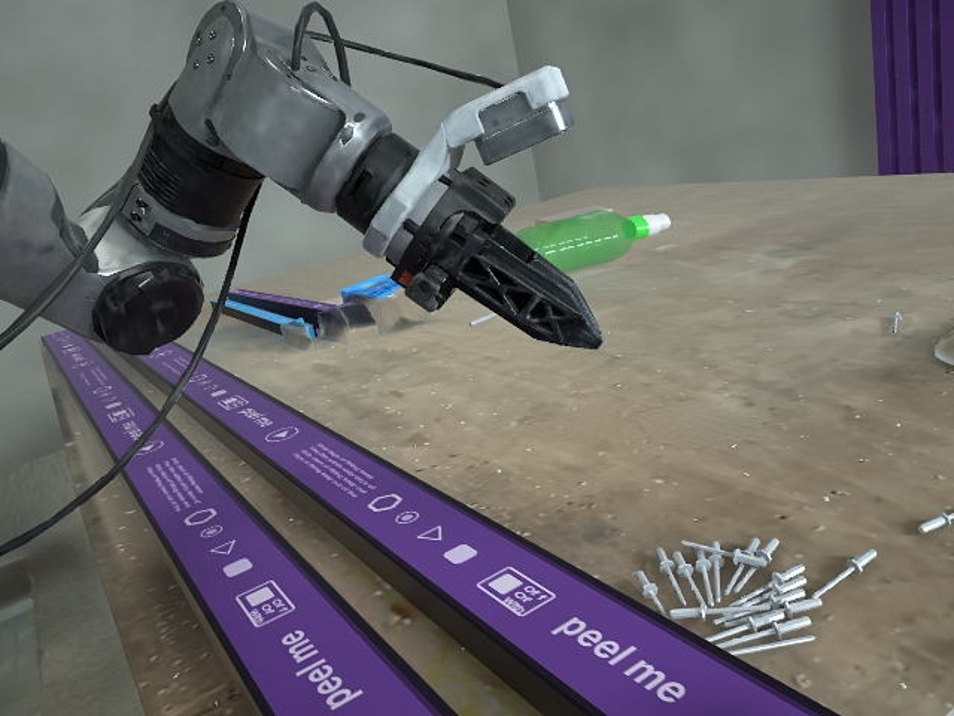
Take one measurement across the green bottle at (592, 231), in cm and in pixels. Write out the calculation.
Actual size ≈ 6.9 cm
Edges: (588, 212), (600, 263)
Size in the image = √((600 - 588)² + (263 - 212)²) = 52 px
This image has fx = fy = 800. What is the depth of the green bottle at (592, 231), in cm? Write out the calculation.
Distance from the camera = focal length · actual size / size in the image = 800 · 6.9 / 52 = 106.2 cm
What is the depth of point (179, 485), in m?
0.541
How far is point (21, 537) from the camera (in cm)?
39.2
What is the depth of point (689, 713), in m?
0.261
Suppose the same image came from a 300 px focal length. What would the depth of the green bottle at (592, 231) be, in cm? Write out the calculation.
Distance from the camera = focal length · actual size / size in the image = 300 · 6.9 / 52 = 39.8 cm
